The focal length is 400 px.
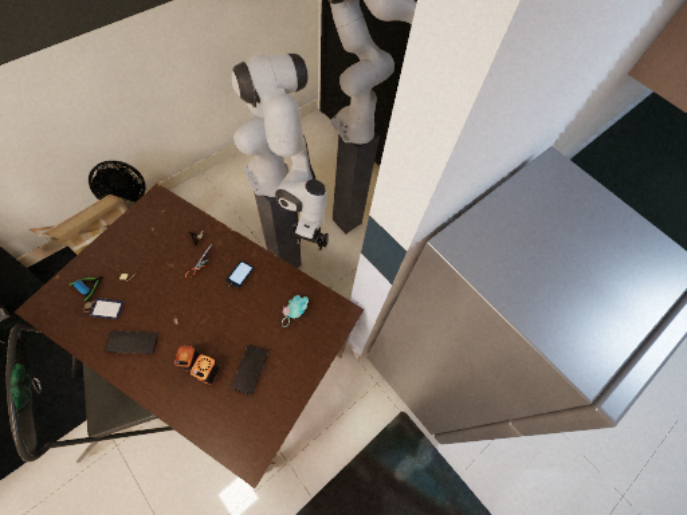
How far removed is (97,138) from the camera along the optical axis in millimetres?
2088

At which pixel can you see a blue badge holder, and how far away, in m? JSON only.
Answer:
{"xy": [114, 307], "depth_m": 1.551}

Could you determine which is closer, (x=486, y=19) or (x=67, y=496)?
(x=486, y=19)

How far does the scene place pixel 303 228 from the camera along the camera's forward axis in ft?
4.680

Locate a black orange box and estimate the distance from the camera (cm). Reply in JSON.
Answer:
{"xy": [207, 368], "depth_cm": 138.1}

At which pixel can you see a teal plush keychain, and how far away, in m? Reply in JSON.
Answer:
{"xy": [298, 307], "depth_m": 1.552}

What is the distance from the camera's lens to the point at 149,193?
1.797 m

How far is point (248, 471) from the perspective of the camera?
1340 millimetres

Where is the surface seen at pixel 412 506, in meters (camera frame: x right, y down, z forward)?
(0.337, 1.213, 1.961)

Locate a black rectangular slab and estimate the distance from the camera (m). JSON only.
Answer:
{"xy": [243, 384], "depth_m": 1.452}

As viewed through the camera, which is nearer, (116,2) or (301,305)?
(301,305)

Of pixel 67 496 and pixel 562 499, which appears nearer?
pixel 67 496

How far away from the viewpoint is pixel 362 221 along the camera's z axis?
2.672m

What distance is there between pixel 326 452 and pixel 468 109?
6.204 feet

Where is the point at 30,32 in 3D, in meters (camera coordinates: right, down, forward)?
(-1.229, -0.882, 1.578)

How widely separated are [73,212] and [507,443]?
273.3cm

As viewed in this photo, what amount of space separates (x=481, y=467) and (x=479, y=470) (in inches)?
0.59

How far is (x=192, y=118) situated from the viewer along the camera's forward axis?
2.395 m

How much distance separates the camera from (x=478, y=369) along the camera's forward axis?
121.9 cm

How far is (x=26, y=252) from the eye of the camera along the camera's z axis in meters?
2.311

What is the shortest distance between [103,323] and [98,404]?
399 mm

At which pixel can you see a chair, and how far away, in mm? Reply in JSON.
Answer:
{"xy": [120, 407], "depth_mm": 1670}

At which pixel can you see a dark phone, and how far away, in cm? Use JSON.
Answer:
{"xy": [121, 345], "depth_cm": 148.5}
